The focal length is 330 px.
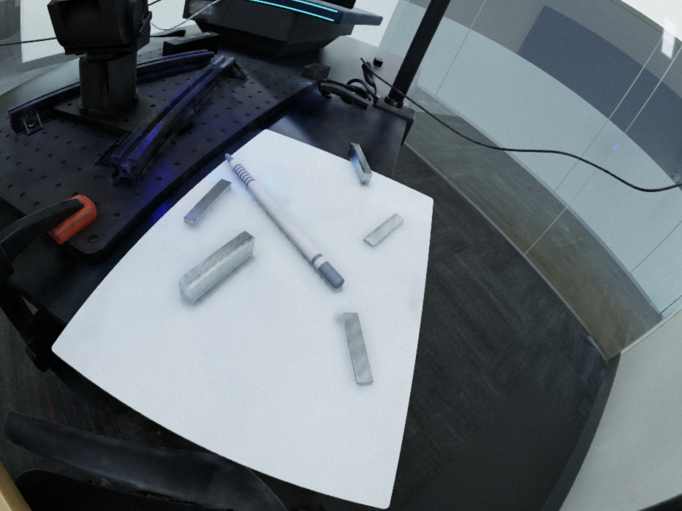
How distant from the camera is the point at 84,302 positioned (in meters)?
0.163

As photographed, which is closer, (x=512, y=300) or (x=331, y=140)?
(x=331, y=140)

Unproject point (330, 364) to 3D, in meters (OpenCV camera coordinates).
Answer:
(-0.007, 0.063, 0.186)

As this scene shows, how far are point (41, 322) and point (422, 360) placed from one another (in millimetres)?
1117

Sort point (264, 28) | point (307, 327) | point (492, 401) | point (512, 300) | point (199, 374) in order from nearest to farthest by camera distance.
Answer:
point (199, 374)
point (307, 327)
point (264, 28)
point (492, 401)
point (512, 300)

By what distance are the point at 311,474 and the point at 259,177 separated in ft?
0.778

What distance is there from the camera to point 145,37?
23.2 cm

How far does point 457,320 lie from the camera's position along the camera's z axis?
1.295 meters

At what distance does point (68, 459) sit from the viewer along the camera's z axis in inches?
7.06

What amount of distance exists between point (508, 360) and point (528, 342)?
8.09 inches

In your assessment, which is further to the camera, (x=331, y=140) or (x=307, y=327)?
(x=331, y=140)

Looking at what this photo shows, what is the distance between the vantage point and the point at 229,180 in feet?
0.884

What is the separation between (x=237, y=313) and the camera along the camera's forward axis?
0.623ft

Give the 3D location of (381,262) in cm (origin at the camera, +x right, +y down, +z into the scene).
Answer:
(3.2, 0.5, 25.7)

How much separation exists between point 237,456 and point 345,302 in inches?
4.73

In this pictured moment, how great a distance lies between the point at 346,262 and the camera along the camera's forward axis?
0.805 feet

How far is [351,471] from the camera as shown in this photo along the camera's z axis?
0.476 feet
